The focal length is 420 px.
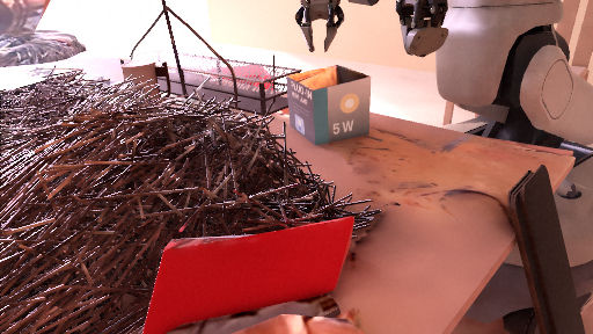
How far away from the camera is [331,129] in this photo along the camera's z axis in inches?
31.85

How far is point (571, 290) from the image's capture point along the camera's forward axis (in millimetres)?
587

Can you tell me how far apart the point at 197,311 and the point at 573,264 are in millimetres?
818

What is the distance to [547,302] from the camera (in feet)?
1.74

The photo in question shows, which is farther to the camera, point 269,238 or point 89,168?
point 89,168

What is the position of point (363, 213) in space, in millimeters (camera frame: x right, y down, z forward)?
(88, 62, 553)

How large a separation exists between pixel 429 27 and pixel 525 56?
39.3 centimetres

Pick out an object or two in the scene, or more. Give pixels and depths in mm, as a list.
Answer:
- red box (216, 270): 404 mm
- cardboard box (343, 100): 794 mm
- long grey perforated panel (181, 81): 1112 mm

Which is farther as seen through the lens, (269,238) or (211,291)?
(269,238)

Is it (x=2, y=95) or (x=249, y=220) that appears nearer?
(x=249, y=220)

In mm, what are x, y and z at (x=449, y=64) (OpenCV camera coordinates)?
(331, -221, 899)

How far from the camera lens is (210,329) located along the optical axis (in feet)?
1.23

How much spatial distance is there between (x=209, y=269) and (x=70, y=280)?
0.15 m

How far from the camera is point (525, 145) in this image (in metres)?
0.80

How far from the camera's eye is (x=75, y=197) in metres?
0.43

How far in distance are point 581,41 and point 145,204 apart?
1968 millimetres

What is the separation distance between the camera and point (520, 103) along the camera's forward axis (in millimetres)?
847

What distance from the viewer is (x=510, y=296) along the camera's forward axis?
909mm
